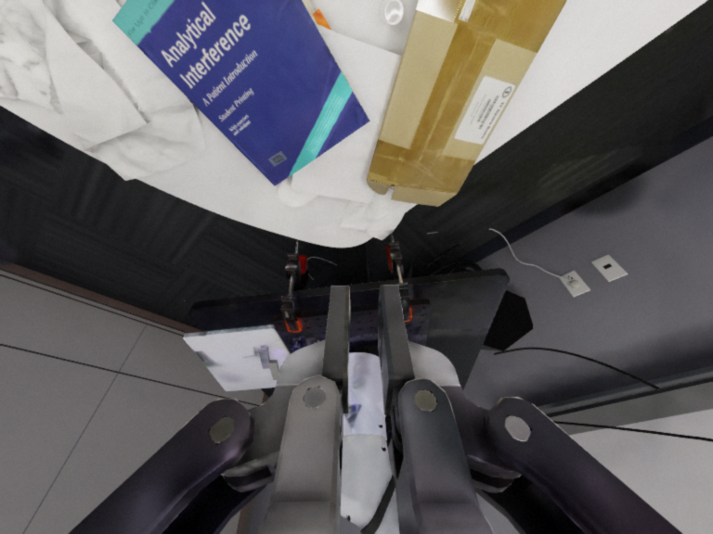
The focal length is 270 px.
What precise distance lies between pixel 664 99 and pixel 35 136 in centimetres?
247.6

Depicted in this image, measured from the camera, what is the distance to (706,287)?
88.4cm

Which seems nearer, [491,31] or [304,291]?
[491,31]

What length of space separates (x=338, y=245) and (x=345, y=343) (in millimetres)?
517

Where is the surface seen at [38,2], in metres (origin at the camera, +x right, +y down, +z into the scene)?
(-0.354, -0.295, 0.302)

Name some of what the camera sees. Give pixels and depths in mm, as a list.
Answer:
- blue book [243, 66]: 327 mm
- brown cardboard box [473, 38]: 302 mm
- board [239, 349]: 593 mm

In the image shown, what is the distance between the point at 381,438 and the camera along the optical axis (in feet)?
1.53

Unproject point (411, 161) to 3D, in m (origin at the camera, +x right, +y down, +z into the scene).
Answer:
(0.081, -0.154, 0.397)

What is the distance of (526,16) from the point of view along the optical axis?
0.972ft

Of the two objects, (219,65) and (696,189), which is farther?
(696,189)

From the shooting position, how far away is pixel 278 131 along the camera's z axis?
381 mm

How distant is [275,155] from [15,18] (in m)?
0.30

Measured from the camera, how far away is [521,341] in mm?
1177

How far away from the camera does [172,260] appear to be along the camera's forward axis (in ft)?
5.17

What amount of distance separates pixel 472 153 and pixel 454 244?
4.001ft

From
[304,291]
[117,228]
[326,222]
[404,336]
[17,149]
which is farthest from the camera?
[117,228]

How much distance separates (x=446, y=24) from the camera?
0.956ft

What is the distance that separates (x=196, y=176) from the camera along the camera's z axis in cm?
46.8
